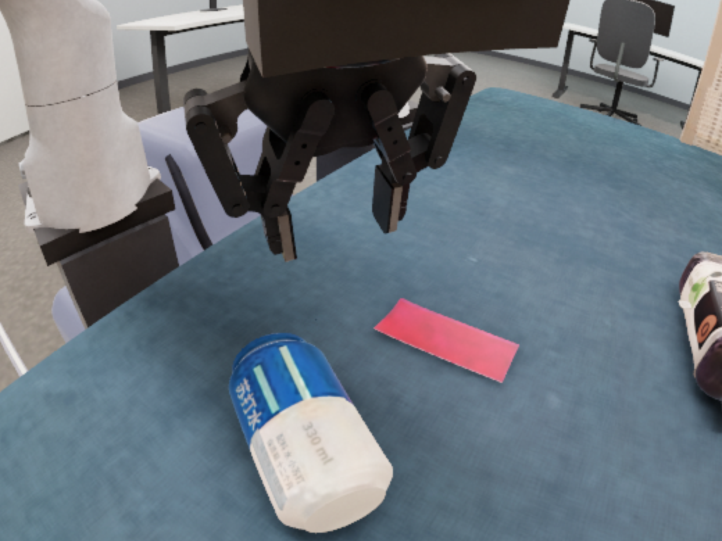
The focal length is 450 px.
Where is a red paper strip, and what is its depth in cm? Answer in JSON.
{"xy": [492, 358], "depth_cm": 33.1}
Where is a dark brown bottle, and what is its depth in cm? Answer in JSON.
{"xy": [710, 279], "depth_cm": 34.5}
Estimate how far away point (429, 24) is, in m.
0.10
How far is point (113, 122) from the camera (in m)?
0.40
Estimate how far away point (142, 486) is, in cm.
21.1
